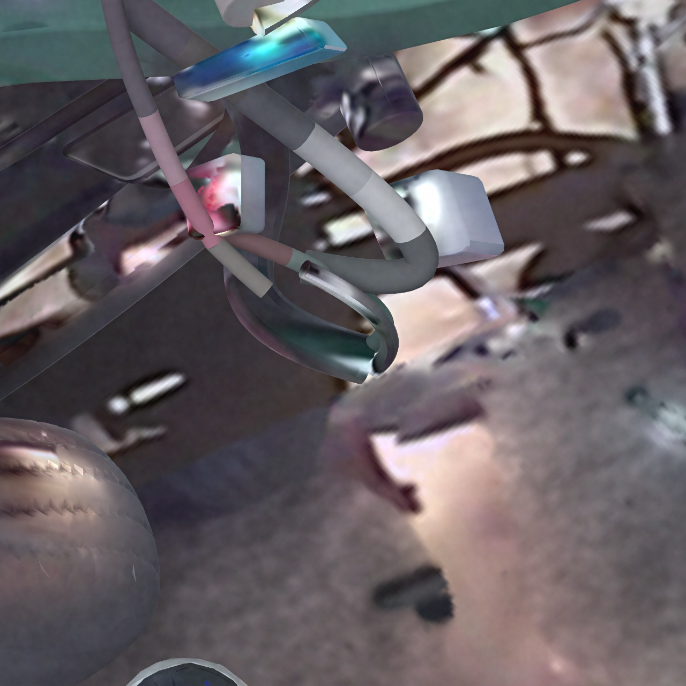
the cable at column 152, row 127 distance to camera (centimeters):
73.1
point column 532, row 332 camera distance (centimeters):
121.3
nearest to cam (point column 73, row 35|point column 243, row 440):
point column 73, row 35
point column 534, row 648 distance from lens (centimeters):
113.0
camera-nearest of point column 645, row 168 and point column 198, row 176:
point column 198, row 176
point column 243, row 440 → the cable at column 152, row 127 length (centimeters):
47.1
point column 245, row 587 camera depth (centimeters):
113.2
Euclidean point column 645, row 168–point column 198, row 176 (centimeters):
59.1
